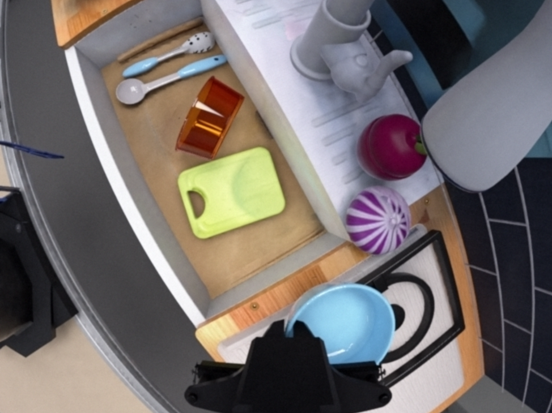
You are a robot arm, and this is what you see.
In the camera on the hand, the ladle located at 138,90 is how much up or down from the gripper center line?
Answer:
up 231 mm
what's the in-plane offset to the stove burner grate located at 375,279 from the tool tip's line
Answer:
right 75 mm / up 23 mm
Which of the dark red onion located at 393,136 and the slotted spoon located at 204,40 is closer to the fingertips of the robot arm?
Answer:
the dark red onion
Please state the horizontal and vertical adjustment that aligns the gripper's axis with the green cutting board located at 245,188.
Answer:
left 48 mm / up 107 mm
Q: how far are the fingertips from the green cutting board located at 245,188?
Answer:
170 mm
